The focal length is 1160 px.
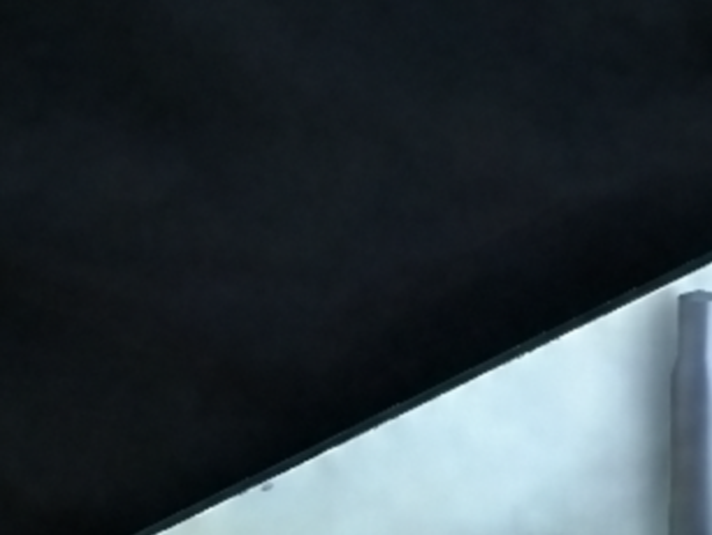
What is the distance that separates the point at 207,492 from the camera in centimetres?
18.6

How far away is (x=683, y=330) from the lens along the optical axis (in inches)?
6.19

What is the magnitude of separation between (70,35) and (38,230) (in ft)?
0.09

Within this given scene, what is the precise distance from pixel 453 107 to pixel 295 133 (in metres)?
0.02

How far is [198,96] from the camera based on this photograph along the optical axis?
0.538ft

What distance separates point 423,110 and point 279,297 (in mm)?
33

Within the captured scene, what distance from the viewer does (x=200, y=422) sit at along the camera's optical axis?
0.596 feet

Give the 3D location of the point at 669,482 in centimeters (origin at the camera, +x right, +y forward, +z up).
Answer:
(4.5, 16.4, -3.1)

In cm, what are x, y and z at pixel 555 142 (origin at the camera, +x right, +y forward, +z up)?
(2.8, 16.4, 1.8)

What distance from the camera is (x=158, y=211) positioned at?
0.542 feet

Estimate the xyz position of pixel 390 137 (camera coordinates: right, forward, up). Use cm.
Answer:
(0.5, 16.2, 1.8)

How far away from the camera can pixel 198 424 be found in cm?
18.2

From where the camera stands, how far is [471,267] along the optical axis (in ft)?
0.55

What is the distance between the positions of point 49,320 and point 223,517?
0.130ft

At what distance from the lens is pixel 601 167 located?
6.44 inches

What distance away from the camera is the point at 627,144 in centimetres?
16.5
